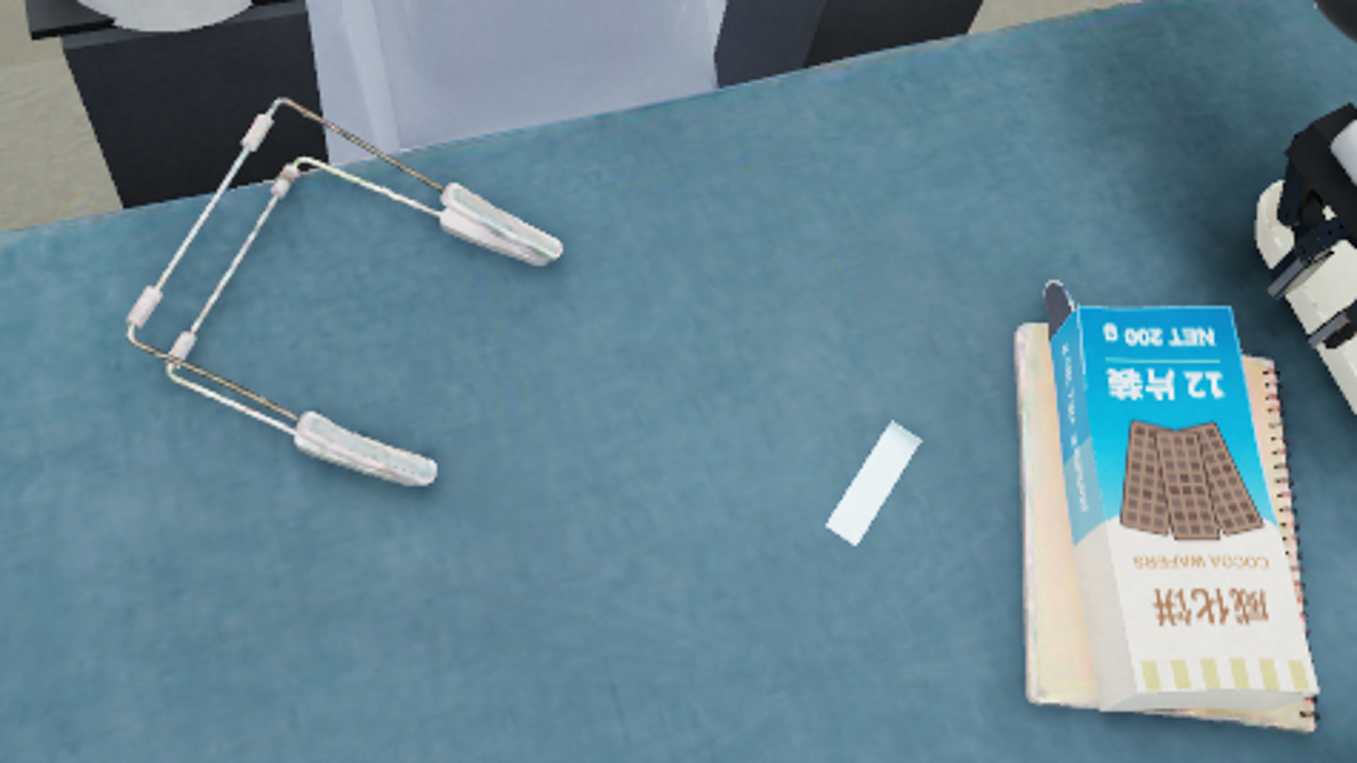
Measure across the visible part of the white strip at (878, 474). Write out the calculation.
Real size ~ 7.0 cm
Endpoints: (840, 537), (905, 431)
Size in pixels = sqrt((905 - 840)**2 + (537 - 431)**2) = 124 px
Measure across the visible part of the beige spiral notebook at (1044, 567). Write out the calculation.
Real size ~ 20.3 cm
Endpoints: (1014, 343), (1063, 705)
Size in pixels = sqrt((1063 - 1014)**2 + (705 - 343)**2) = 365 px
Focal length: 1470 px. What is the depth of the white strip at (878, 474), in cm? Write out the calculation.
Distance = focal length * real size / size in pixels = 1470 * 7.0 / 124 = 83.0 cm
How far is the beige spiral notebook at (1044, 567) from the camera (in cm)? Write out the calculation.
Distance = focal length * real size / size in pixels = 1470 * 20.3 / 365 = 81.8 cm
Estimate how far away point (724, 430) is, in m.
0.80
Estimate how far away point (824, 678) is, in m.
0.74
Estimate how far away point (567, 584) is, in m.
0.74
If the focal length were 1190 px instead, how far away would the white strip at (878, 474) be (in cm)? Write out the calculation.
Distance = focal length * real size / size in pixels = 1190 * 7.0 / 124 = 67.2 cm
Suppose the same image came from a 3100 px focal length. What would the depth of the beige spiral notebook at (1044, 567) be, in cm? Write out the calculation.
Distance = focal length * real size / size in pixels = 3100 * 20.3 / 365 = 172.4 cm
